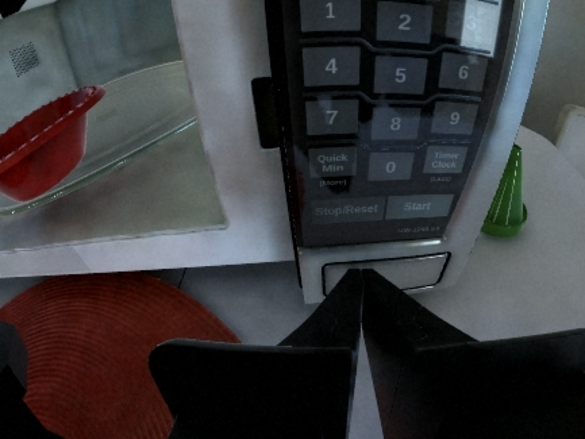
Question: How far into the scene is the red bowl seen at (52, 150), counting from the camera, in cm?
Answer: 17.3 centimeters

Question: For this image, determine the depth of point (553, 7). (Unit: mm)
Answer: 346 millimeters

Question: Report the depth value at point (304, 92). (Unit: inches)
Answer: 3.5 inches

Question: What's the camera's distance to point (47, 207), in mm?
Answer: 213 millimeters

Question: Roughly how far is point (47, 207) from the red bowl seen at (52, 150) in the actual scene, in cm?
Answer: 6.8 centimeters

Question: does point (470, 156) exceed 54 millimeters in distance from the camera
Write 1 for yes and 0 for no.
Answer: 1

